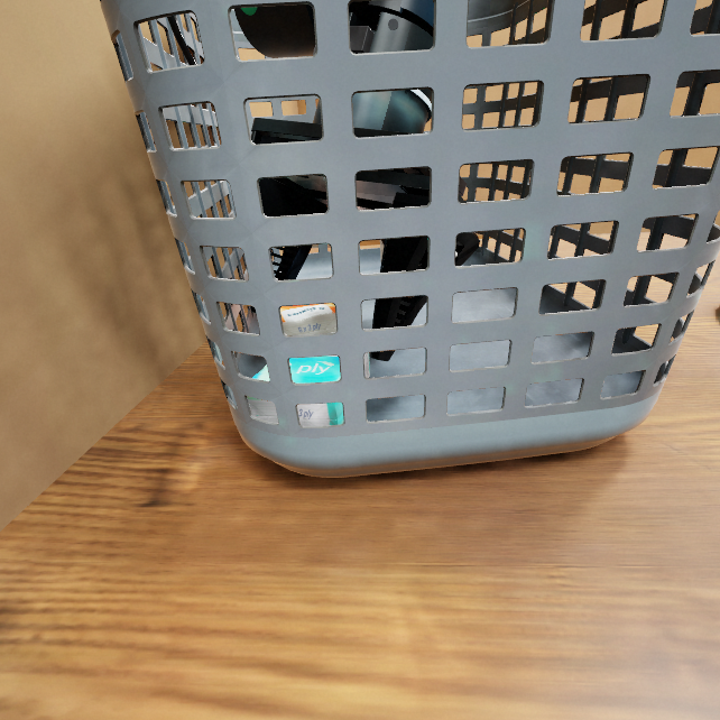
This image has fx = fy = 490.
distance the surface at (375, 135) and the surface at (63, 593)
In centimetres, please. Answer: 23
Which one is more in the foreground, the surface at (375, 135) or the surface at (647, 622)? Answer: surface at (647, 622)
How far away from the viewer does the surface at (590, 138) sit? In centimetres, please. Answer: 17
